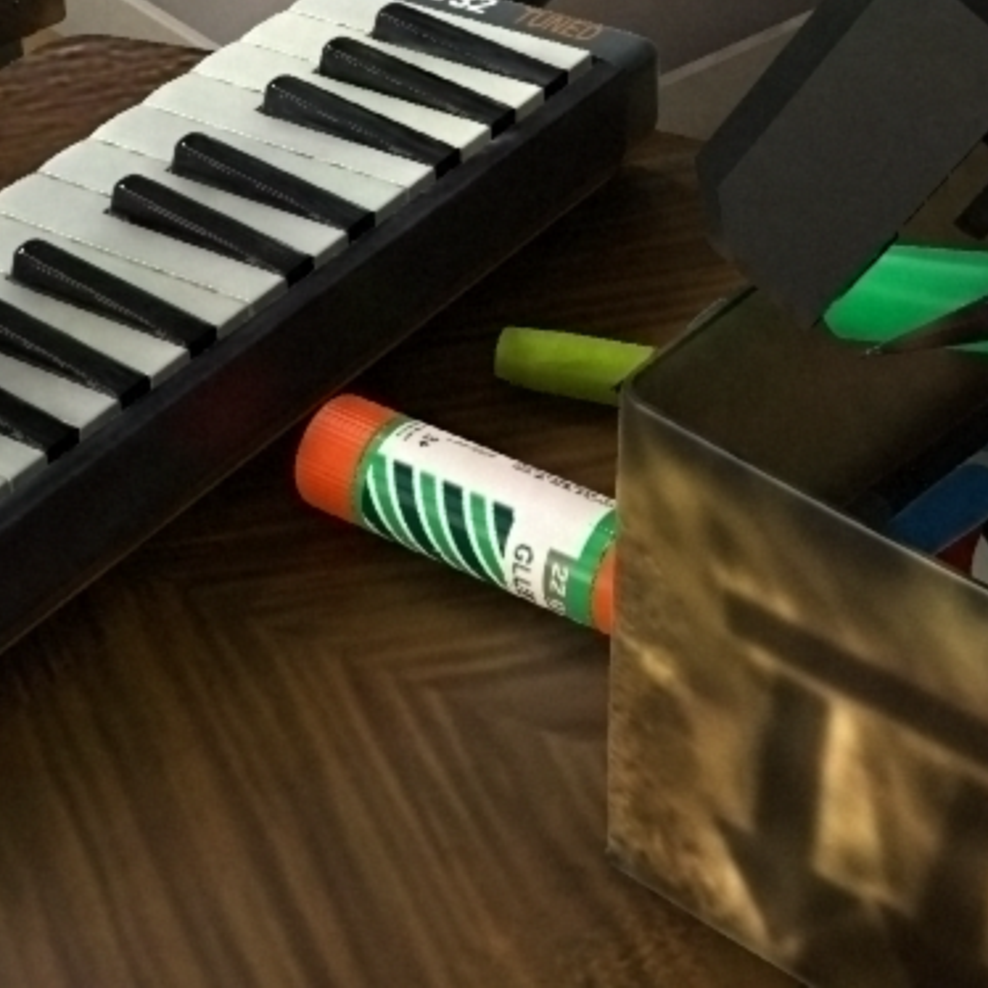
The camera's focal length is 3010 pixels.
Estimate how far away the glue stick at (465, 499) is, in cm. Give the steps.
True size ≈ 2.5 cm
Endpoints: (439, 559), (487, 449)
Size in pixels = sqrt((487 - 439)^2 + (559 - 449)^2) = 120 px
Distance from the camera = focal length * true size / size in pixels = 3010 * 2.5 / 120 = 62.7 cm
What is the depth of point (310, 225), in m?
0.683
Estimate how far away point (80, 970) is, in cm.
55.2
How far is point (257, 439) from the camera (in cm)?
66.1
